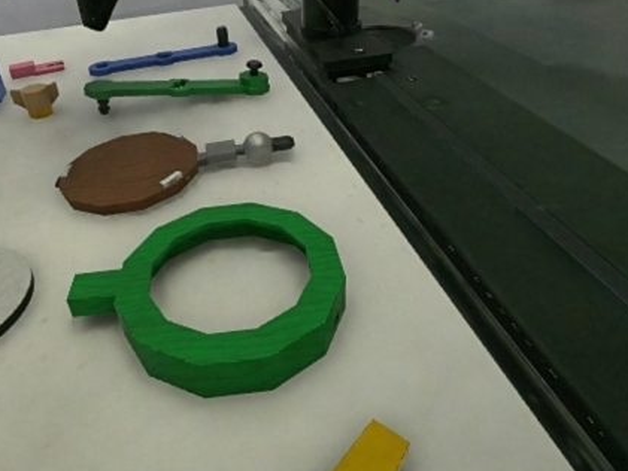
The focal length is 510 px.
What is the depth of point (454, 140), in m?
0.372
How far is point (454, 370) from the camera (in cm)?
21.2
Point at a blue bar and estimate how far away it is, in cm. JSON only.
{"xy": [121, 66], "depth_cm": 55.2}
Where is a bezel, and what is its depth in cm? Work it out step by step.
Position in the image: (114, 289)
Opposite edges: (135, 354), (334, 240)
Span in the image = √((334 - 135)² + (354 - 240)²) = 229 px
Physical span ≈ 10.6 cm
Depth = focal length · physical span / span in the image = 510 · 10.6 / 229 = 23.6 cm
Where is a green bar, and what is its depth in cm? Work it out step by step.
Position in the image: (96, 88)
Opposite edges: (89, 98), (268, 76)
Span in the image = √((268 - 89)² + (98 - 76)²) = 180 px
Physical span ≈ 15.8 cm
Depth = focal length · physical span / span in the image = 510 · 15.8 / 180 = 44.8 cm
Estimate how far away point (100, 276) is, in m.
0.246
